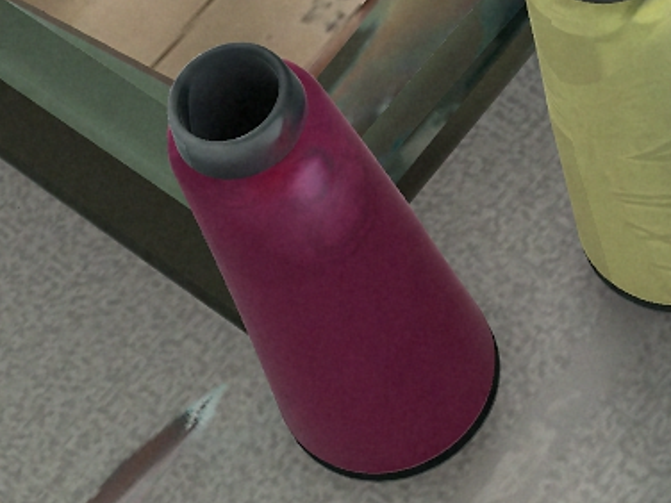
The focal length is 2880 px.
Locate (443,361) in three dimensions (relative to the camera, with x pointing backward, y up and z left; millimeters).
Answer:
(-859, -33, -32)

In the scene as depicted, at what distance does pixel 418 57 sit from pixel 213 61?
142mm

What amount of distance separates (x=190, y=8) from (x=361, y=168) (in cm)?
11.3

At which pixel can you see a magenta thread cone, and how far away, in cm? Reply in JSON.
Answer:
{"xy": [322, 279], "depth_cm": 80.5}

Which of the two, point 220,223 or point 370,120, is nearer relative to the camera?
point 220,223

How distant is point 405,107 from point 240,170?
167 millimetres

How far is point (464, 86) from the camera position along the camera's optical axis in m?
0.94

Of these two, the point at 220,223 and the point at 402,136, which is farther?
the point at 402,136

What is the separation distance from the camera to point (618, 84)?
2.600 ft

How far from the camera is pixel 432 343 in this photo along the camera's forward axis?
0.85 metres

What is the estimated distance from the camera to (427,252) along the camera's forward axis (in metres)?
0.84

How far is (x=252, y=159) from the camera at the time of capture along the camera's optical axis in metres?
0.76

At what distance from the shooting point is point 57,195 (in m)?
0.97

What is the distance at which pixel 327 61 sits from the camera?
86.5 cm

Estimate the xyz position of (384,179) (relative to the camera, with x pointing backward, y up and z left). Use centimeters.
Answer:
(-81.8, 2.1, -1.4)

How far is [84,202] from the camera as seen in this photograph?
96.0 cm

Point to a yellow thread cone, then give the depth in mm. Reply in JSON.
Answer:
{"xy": [652, 234], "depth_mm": 853}

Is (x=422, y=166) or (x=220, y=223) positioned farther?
(x=422, y=166)

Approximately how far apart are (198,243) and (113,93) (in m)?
0.06
